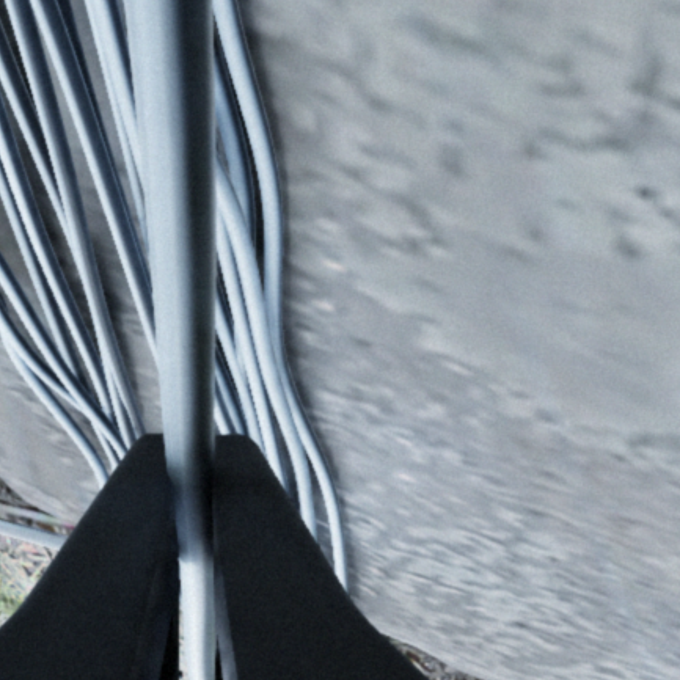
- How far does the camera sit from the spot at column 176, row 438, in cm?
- about 9.1 centimeters
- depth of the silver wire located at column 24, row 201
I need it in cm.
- about 25.7 centimeters
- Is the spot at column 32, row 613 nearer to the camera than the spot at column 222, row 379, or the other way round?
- the spot at column 32, row 613
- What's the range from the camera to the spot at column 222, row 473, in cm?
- about 10.1 centimeters
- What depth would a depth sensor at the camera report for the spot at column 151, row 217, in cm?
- about 6.7 centimeters
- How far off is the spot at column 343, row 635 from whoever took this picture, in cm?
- about 7.6 centimeters
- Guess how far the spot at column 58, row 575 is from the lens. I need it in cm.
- about 8.3 centimeters
